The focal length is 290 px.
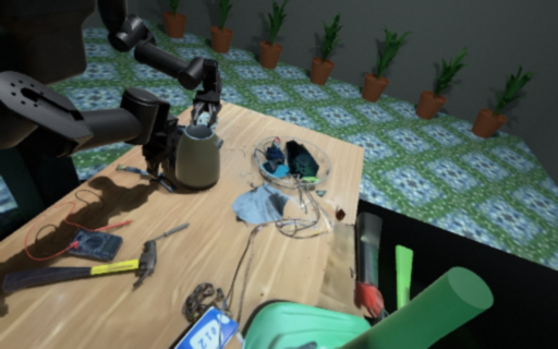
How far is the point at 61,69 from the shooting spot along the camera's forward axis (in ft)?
2.347

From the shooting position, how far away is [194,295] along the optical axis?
70.5 cm

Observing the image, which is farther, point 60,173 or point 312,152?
point 312,152

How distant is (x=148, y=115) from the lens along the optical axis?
2.176 ft

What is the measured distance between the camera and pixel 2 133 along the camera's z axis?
435 mm

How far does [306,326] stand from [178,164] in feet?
2.021

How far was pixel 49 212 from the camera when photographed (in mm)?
807

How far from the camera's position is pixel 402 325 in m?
0.411

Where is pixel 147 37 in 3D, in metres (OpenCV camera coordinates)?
(-0.491, -0.512, 1.070)

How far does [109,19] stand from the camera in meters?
0.912

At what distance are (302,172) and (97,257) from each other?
71.4 centimetres

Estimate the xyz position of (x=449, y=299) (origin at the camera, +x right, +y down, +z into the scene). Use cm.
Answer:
(20.7, 15.1, 34.6)

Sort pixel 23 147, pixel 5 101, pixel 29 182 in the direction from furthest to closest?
pixel 29 182 → pixel 23 147 → pixel 5 101

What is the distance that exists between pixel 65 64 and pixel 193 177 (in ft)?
1.442

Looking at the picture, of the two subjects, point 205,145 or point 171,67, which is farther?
point 171,67

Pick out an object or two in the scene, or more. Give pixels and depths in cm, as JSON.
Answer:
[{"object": "olive-beige kettle", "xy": [204, 153], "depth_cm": 89.7}, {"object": "black faceted chunk", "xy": [273, 164], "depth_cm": 111.2}, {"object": "multimeter", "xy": [108, 249], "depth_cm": 73.7}, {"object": "blue-grey cloth", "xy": [246, 206], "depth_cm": 96.9}]

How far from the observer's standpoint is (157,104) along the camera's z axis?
67.7 centimetres

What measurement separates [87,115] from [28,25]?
254 mm
